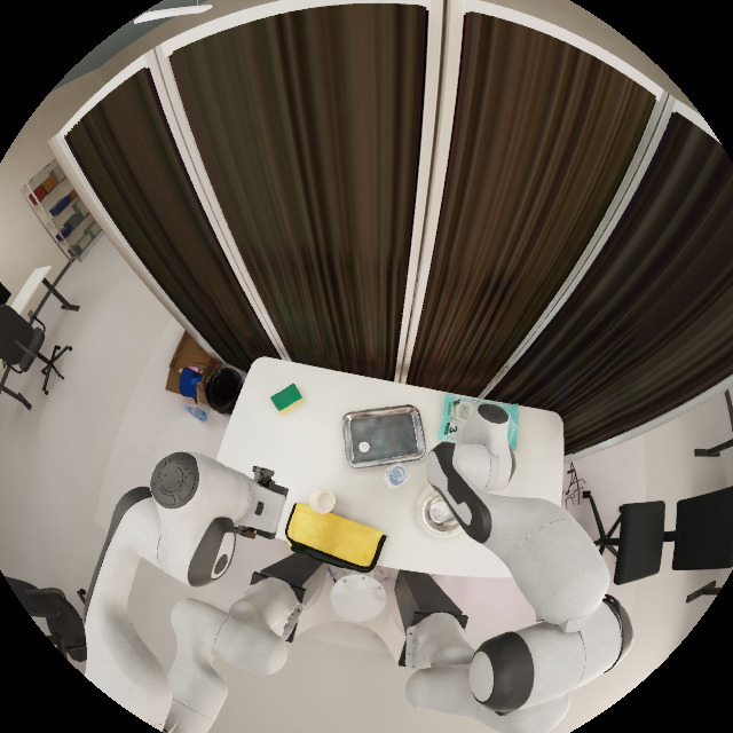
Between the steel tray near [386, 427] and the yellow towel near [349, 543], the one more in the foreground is the yellow towel.
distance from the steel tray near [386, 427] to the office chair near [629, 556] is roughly 144.4 cm
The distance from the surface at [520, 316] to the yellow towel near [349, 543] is 89.0 cm.
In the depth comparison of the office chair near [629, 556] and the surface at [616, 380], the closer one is the surface at [616, 380].
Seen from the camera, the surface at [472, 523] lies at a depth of 34.5 cm.
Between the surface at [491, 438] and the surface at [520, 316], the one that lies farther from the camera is the surface at [520, 316].
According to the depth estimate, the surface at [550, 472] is 81.4 cm from the camera.
